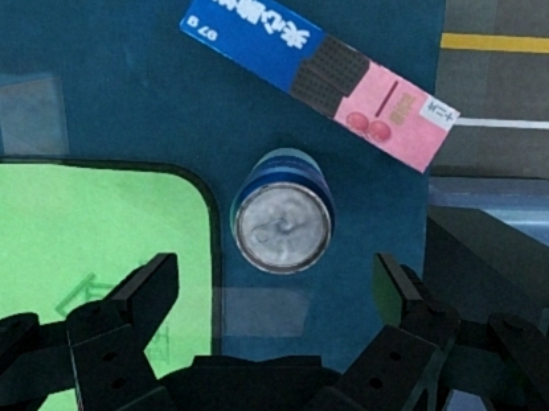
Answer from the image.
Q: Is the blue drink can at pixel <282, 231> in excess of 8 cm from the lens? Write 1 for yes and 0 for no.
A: 1
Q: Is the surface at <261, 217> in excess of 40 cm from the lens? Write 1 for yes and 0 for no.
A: 0
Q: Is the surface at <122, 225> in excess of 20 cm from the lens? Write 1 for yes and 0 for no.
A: 1
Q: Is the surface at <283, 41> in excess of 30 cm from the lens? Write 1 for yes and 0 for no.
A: 0
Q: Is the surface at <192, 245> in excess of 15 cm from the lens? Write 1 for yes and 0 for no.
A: 1
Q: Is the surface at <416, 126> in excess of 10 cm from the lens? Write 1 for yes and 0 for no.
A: 1
